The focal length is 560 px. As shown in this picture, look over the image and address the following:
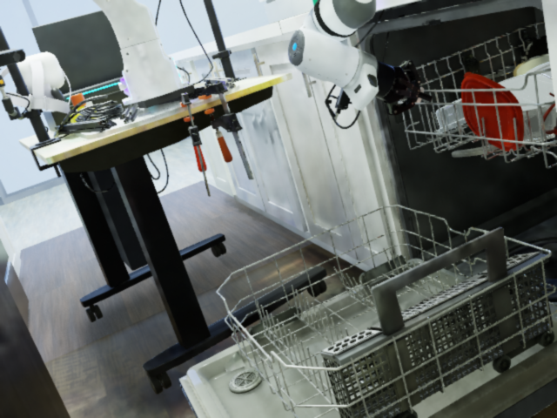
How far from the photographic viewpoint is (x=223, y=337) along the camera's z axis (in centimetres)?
166.2

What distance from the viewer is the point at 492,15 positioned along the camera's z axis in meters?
1.545

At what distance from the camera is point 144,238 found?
4.950ft

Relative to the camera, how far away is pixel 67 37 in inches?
71.72

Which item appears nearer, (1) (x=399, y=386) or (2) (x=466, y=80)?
(1) (x=399, y=386)

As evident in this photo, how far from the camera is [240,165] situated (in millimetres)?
2741

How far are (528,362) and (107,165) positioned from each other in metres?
1.058

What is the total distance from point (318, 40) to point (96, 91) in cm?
102.5

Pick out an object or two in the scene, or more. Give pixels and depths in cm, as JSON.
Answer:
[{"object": "cabinet door", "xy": [278, 188], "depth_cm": 234.8}, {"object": "dishwasher rack", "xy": [284, 316], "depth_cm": 141.2}, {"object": "cutlery basket", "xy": [393, 321], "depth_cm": 92.6}]

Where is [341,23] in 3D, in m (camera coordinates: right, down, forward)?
(0.127, -0.372, 1.132)

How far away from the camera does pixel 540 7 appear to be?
90.2 cm

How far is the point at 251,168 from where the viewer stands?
2.561 m

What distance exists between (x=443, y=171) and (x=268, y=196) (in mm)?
1071

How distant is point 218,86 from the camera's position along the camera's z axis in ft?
4.669

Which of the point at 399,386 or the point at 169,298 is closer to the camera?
the point at 399,386

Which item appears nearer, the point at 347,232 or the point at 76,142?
the point at 76,142

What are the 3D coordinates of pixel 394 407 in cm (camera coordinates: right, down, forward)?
(20.0, 34.3, 97.0)

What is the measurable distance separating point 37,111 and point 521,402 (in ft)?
4.598
